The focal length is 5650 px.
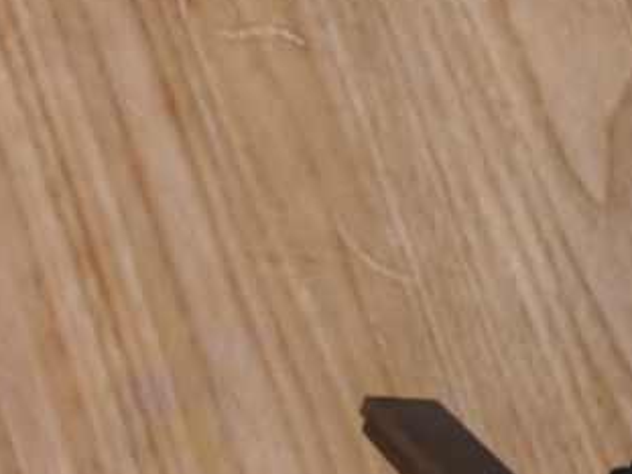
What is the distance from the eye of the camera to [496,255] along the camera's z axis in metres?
1.182

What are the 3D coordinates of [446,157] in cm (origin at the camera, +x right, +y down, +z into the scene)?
(2.7, -1.7, 119.2)

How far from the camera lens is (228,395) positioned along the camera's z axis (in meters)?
1.123

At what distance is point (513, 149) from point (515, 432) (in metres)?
0.076

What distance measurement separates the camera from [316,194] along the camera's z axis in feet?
3.829

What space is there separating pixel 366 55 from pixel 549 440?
0.097 metres

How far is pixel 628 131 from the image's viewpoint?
1.224 meters

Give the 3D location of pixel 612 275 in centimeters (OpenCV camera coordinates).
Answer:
(6.3, 0.8, 119.6)

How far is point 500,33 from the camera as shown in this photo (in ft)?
4.011

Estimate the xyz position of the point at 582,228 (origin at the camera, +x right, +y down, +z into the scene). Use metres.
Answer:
(0.056, -0.002, 1.199)

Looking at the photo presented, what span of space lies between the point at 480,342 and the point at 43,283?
3.98 inches

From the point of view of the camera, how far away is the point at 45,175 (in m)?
1.133

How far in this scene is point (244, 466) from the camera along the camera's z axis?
111.4cm

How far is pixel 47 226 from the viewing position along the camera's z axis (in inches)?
44.31

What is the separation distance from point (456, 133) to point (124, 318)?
0.109 m

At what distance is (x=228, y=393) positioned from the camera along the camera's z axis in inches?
44.21
